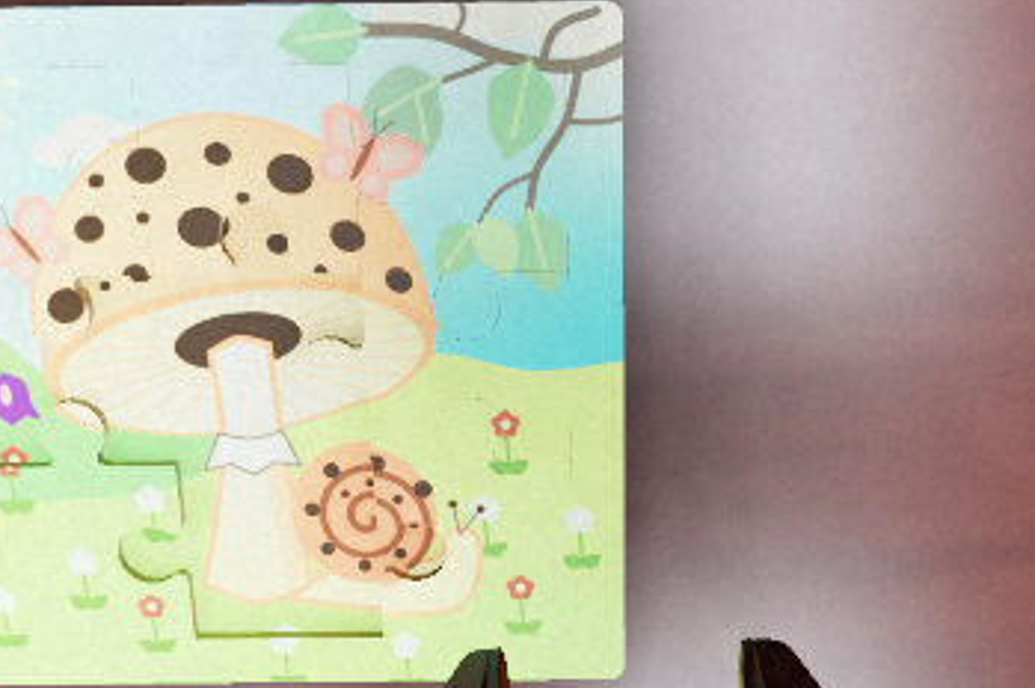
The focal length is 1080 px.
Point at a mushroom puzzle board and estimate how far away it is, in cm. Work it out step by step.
Position in the image: (295, 570)
Opposite edges: (235, 6), (244, 681)
Size in pixels = √((244 − 235)² + (681 − 6)²) = 675 px
Physical size ≈ 14.4 cm
Depth = focal length × physical size ÷ size in pixels = 1080 × 14.4 ÷ 675 = 23.0 cm
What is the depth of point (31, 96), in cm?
20.4
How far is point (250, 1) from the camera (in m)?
0.205
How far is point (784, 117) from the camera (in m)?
0.211
